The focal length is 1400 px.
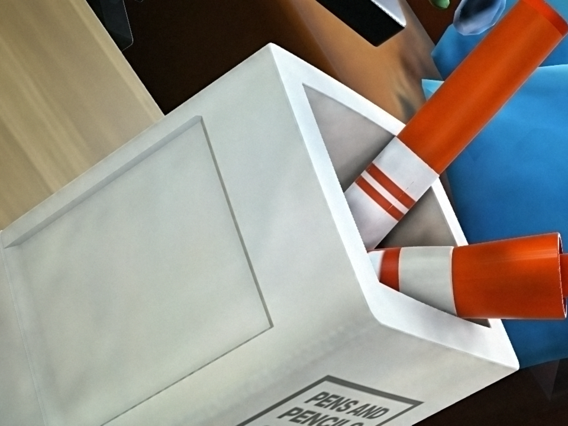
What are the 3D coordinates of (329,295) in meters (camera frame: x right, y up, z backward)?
(0.009, -0.016, -0.266)

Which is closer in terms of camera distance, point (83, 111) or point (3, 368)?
point (3, 368)

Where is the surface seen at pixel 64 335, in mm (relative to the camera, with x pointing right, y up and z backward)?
(-48, -26, -302)

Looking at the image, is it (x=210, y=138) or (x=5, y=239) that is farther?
(x=5, y=239)

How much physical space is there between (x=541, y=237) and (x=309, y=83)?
5.9cm

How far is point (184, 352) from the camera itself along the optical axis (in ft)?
0.928

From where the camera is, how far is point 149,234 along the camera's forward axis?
296 mm

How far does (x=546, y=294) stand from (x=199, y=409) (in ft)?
0.250

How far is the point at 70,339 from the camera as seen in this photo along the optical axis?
0.300 metres

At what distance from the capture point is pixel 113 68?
0.451 metres

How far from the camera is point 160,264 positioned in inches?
11.49

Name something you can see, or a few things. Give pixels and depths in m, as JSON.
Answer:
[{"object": "orange white marker", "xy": [391, 168], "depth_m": 0.319}]

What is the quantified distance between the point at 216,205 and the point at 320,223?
1.07 inches

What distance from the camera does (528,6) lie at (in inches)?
12.43

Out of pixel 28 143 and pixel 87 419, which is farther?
pixel 28 143

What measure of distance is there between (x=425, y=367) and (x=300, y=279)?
0.038m

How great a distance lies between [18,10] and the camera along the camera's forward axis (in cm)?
41.8

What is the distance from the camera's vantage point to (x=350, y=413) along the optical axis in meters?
0.299
